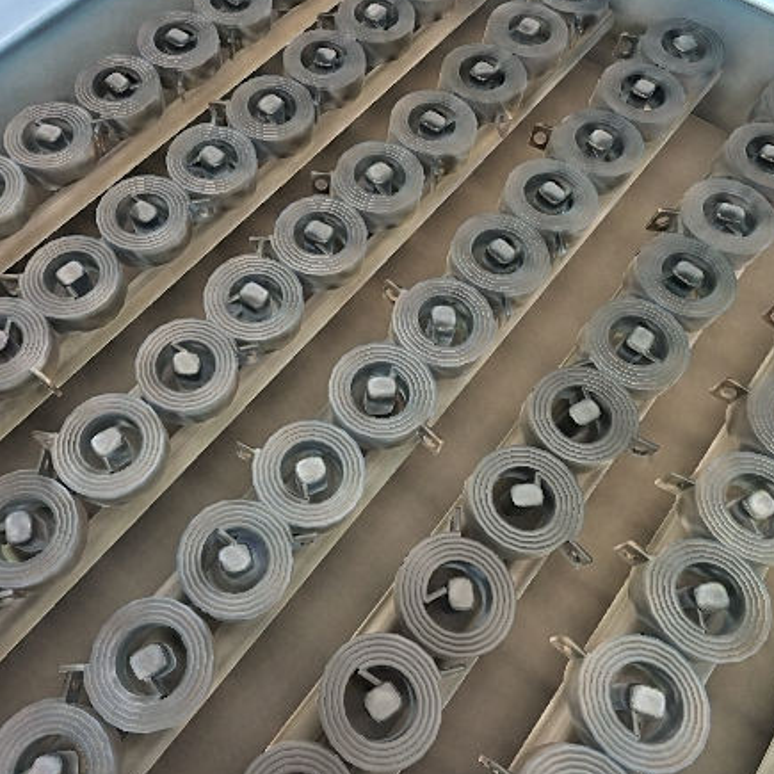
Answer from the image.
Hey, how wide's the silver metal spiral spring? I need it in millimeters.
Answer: 22 mm
